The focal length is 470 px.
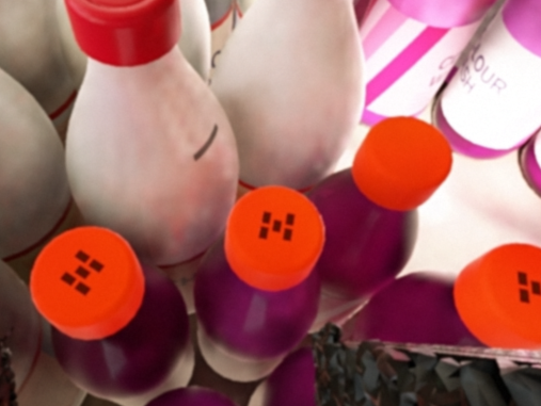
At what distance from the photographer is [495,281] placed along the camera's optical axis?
138 millimetres

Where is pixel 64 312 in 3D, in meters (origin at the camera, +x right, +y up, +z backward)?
(-0.055, -0.029, -0.120)

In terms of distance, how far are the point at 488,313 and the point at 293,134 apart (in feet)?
0.29

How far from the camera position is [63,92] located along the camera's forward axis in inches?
8.52

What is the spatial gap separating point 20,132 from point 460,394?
6.41 inches

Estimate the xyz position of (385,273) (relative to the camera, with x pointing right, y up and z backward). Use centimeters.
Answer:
(4.6, -2.8, -19.7)

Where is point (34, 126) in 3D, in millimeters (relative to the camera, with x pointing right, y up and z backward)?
(-87, 28, -163)

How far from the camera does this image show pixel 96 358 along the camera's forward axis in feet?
0.49

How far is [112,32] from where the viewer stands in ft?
0.35

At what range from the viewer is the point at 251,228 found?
0.14 meters

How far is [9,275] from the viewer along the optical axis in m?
0.16

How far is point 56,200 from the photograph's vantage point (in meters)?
0.18

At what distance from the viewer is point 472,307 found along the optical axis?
0.468 feet

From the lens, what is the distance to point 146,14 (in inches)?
4.16

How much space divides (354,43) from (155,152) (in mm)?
85
